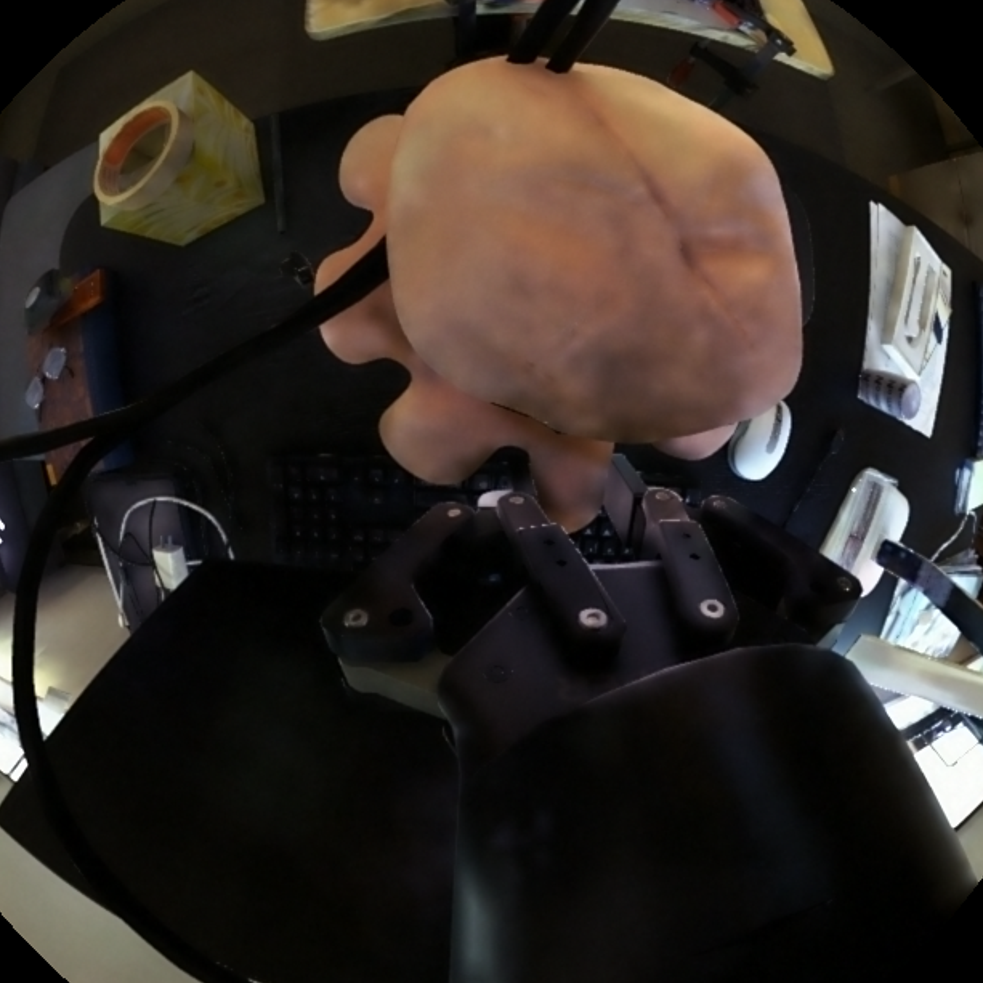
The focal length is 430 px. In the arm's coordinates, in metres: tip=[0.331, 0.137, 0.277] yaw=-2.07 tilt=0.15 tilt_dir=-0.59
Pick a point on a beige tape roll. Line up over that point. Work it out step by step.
Beige tape roll: pixel (177, 148)
Going straight down, the gripper lands at: (515, 407)
Error right in the image ≈ -0.245 m
Error up in the image ≈ 0.242 m
Image right, in the arm's axes = (cos(yaw), sin(yaw)) = (cos(-2.07), sin(-2.07)) = (-0.479, -0.878)
Image up, in the arm's axes = (-sin(yaw), cos(yaw)) = (0.878, -0.479)
Move = error right · image right + error up · image up = -0.245 · (-0.479, -0.878) + 0.242 · (0.878, -0.479) = (0.330, 0.099) m
Goal = tip + move = (0.331, 0.137) + (0.330, 0.099) = (0.661, 0.236) m
Length of the move = √(0.330² + 0.099²) = 0.345 m
Lined up already (within 0.02 m)? 0.345 ≥ 0.02, so no
